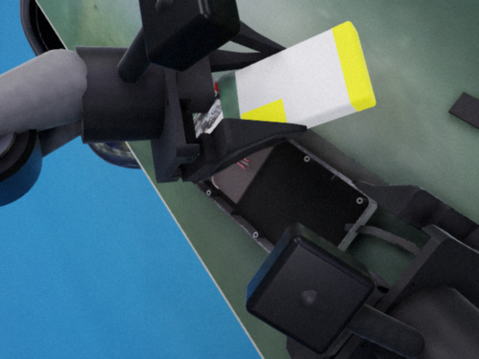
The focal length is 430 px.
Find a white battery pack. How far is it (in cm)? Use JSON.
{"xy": [266, 86], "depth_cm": 30.4}
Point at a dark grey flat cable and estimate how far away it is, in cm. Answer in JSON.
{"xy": [369, 231], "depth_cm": 29.5}
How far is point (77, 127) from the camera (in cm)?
25.3
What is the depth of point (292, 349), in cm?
25.3
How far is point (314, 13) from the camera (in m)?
0.354
